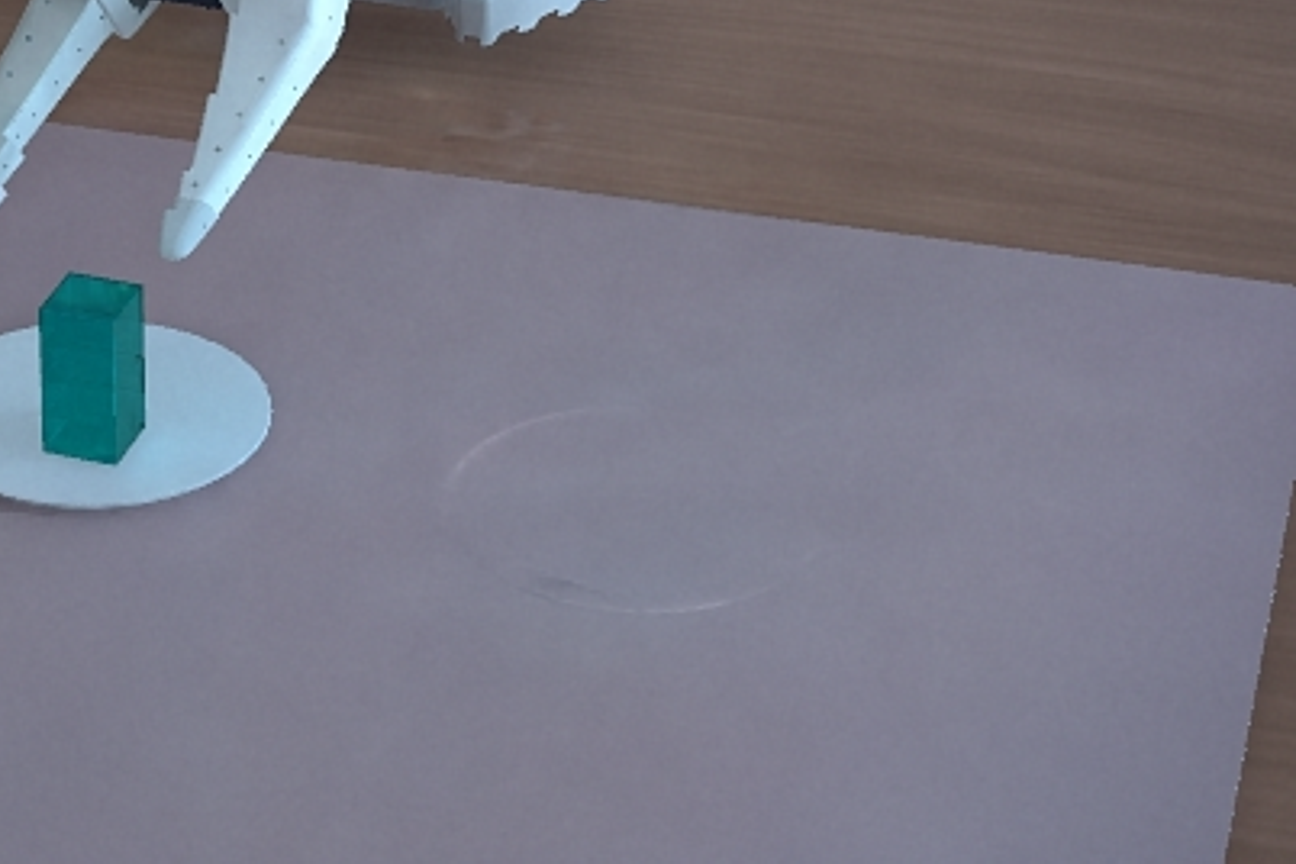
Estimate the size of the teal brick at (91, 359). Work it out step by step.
True size ≈ 4.5 cm
Edge pixels: (91, 277), (91, 461)
Size in pixels = 461 - 277 = 184 px
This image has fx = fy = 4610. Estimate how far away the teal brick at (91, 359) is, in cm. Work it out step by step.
Depth = focal length * true size / size in pixels = 4610 * 4.5 / 184 = 112.7 cm
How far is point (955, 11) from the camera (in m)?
1.355
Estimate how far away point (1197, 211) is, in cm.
124.6
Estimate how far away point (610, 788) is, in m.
1.010
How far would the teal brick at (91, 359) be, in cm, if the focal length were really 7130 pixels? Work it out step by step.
Depth = focal length * true size / size in pixels = 7130 * 4.5 / 184 = 174.4 cm
